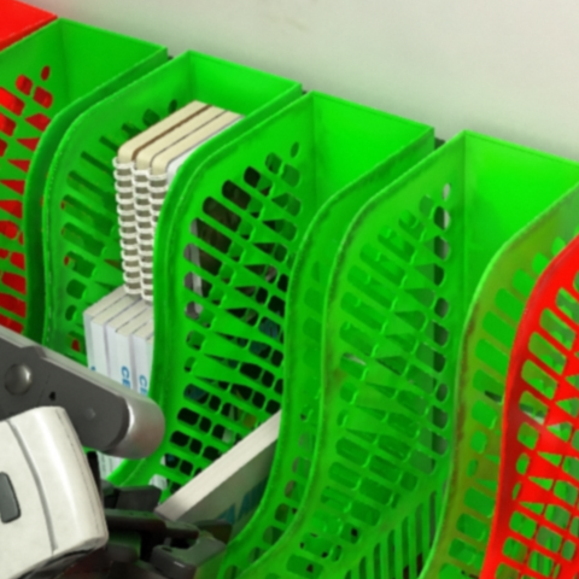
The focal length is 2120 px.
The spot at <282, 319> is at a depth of one hundred twenty-six centimetres.
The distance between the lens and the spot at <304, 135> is one hundred twenty centimetres.
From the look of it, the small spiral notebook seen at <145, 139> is one hundred twenty centimetres from the camera.
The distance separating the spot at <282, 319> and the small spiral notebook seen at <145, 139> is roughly fourteen centimetres.
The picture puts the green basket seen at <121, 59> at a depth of one hundred twenty-seven centimetres.
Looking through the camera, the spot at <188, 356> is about one hundred seventeen centimetres away.
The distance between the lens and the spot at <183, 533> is one hundred four centimetres.
